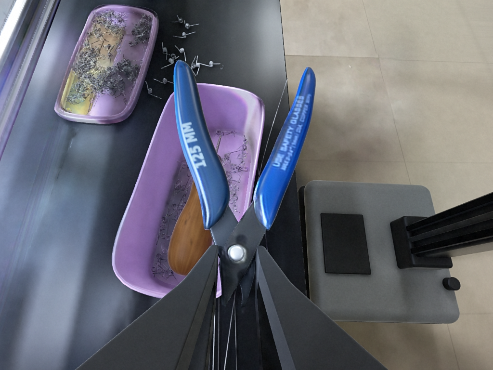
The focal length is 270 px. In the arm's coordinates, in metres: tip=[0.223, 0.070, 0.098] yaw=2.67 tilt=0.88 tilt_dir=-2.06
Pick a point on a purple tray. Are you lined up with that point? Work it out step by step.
Purple tray: pixel (100, 55)
Going straight down, the gripper lands at: (235, 263)
Error right in the picture ~ -0.135 m
Error up in the picture ~ 0.196 m
Picture right, in the arm's axes = (cos(yaw), sin(yaw)) = (cos(2.67), sin(2.67)) = (-0.891, 0.454)
Picture up, in the arm's axes = (-sin(yaw), cos(yaw)) = (-0.454, -0.891)
Move = error right * picture right + error up * picture up = -0.135 * (-0.891, 0.454) + 0.196 * (-0.454, -0.891) = (0.031, -0.236) m
Goal = tip + move = (0.223, 0.070) + (0.031, -0.236) = (0.254, -0.166) m
Distance to move = sqrt(0.031**2 + (-0.236)**2) = 0.238 m
Lined up (within 0.02 m)? 0.238 >= 0.02, so no
